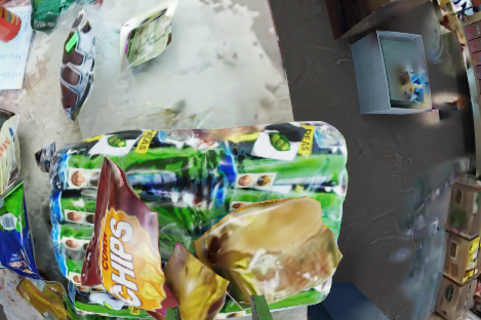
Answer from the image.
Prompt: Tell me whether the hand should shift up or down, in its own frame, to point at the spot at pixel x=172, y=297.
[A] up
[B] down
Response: B

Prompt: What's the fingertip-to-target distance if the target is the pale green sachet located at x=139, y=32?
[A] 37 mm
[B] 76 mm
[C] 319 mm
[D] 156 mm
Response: C

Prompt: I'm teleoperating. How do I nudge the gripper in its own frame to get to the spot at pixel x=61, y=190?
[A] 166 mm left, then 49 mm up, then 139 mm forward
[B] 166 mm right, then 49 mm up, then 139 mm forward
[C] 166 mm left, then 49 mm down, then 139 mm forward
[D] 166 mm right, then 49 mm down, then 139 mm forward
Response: A

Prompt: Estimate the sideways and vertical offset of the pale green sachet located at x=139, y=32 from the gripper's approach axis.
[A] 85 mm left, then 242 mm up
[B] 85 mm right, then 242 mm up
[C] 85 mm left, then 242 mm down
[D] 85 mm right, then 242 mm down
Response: A

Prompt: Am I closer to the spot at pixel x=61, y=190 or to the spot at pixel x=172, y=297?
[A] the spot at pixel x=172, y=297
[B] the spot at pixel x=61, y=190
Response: A

